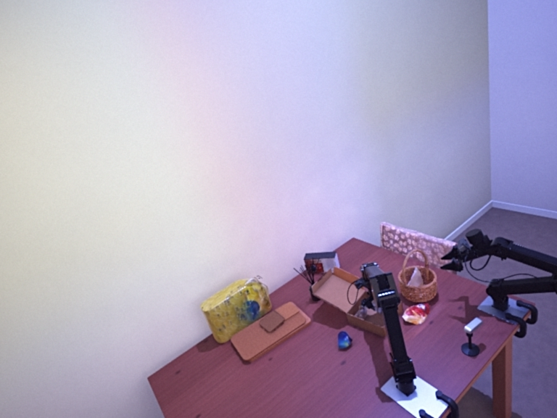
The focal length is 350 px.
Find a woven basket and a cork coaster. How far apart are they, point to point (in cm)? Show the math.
Woven basket: at (424, 295), depth: about 169.0 cm
Cork coaster: at (270, 318), depth: about 185.2 cm
Gap in the image plane: about 76.4 cm
Depth gap = 185.2 - 169.0 = 16.2 cm
Total distance = sqrt(gap in the image plane^2 + depth gap^2) = sqrt(76.4^2 + 16.2^2) = 78.1 cm
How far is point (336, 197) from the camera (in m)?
2.364
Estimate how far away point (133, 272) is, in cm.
170.0
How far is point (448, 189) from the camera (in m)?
3.129
